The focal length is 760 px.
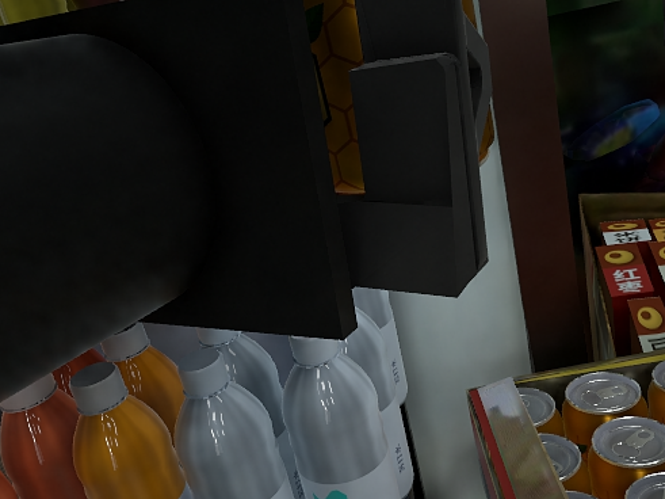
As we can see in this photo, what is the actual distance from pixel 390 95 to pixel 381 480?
41.3 centimetres

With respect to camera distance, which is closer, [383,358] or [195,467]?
[195,467]

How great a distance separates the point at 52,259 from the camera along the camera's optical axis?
0.369ft

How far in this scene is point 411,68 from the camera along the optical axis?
0.139 meters

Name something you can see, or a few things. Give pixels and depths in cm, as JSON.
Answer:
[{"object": "water bottle", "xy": [241, 460], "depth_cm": 48.1}]

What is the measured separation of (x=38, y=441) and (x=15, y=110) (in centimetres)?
44.2

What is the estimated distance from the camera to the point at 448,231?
0.469ft

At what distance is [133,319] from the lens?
0.463 feet

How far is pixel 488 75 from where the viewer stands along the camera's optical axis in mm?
208

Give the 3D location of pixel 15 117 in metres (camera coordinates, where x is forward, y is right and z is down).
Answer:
(0.114, -0.047, -0.020)

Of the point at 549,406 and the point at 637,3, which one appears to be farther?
the point at 637,3

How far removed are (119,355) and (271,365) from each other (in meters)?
0.108

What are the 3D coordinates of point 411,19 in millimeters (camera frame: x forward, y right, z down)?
(143, 15, -43)

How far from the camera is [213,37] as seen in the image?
132 millimetres

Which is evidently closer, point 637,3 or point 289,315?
point 289,315

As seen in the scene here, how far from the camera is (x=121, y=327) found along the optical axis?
0.140 m

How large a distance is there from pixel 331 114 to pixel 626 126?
1.048 m

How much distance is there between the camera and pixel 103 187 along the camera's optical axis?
12.1 cm
